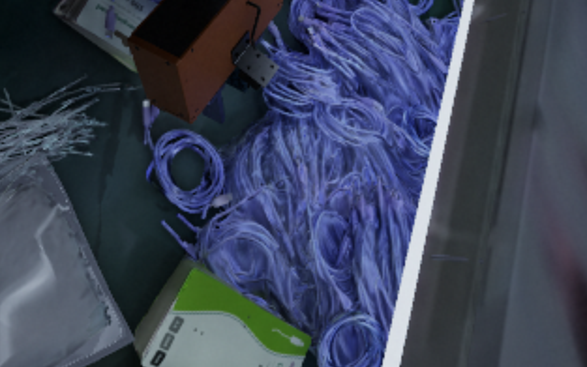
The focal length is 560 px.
- How far is the surface at x=237, y=8 located from the coiled purple cable @ x=147, y=117?
- Around 20.2 cm, point to point.
- Would you say the coiled purple cable @ x=147, y=117 sits under 100 cm away from the camera? (Y/N)
- Y
- For this image, determine the depth of the surface at x=237, y=8.
- Somewhere near 45.0 cm.
